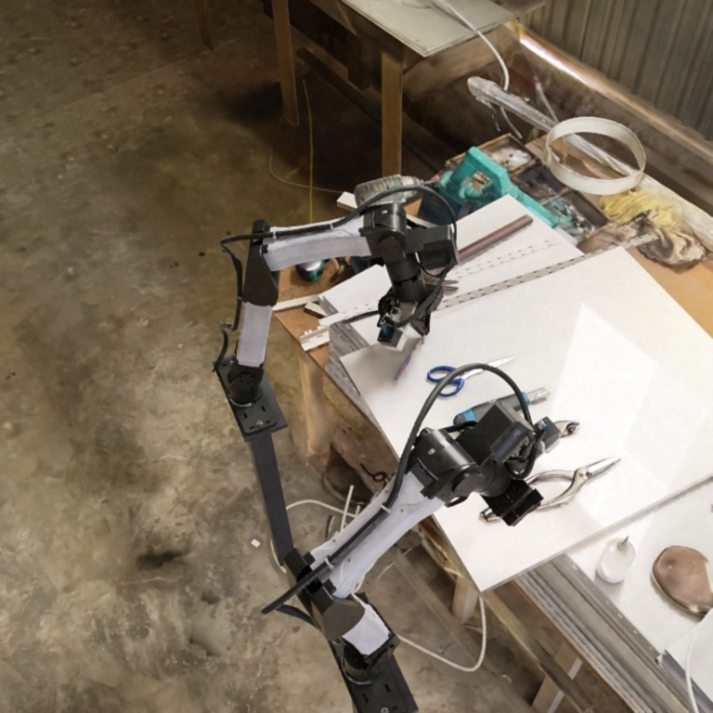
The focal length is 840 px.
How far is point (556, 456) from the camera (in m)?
1.418
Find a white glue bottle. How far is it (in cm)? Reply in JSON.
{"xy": [612, 564], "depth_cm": 125.4}
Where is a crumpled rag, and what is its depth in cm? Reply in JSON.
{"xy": [681, 238], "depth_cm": 199.9}
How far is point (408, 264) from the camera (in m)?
1.431
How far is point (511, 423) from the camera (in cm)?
106.5
